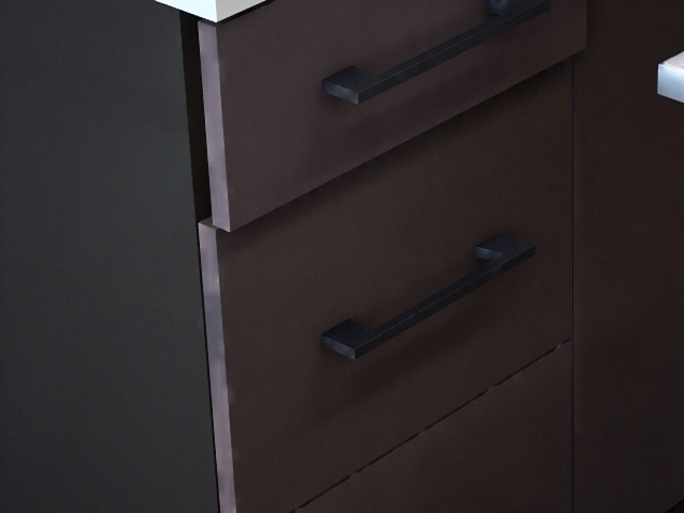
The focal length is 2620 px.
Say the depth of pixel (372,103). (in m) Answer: 2.00
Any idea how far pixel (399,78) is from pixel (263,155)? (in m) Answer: 0.12
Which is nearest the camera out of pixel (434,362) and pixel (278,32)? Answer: pixel (278,32)
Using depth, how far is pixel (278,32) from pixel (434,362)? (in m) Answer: 0.41
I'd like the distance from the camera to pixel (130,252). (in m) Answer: 2.03
